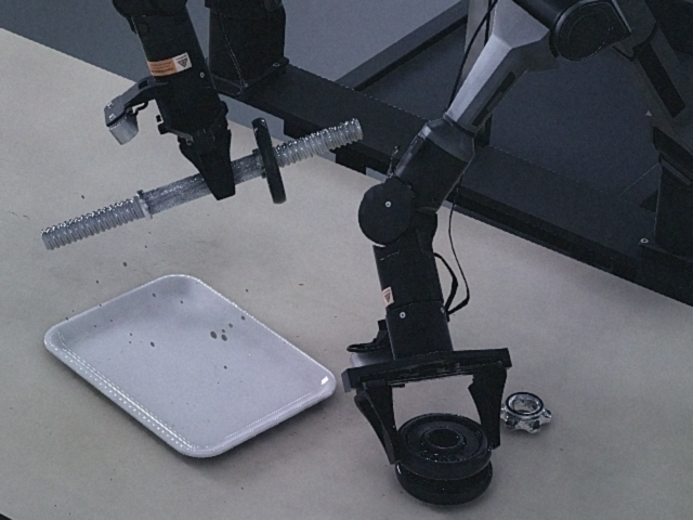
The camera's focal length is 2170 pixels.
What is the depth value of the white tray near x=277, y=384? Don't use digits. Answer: two hundred eighteen centimetres
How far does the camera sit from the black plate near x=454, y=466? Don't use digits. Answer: two hundred two centimetres
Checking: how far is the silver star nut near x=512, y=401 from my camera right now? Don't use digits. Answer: two hundred sixteen centimetres
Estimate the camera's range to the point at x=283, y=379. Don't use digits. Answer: two hundred nineteen centimetres
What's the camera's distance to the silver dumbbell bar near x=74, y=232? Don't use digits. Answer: two hundred twenty-nine centimetres
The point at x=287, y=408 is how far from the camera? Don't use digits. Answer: two hundred fifteen centimetres
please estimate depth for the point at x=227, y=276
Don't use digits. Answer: two hundred thirty-four centimetres
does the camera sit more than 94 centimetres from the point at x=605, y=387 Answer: yes
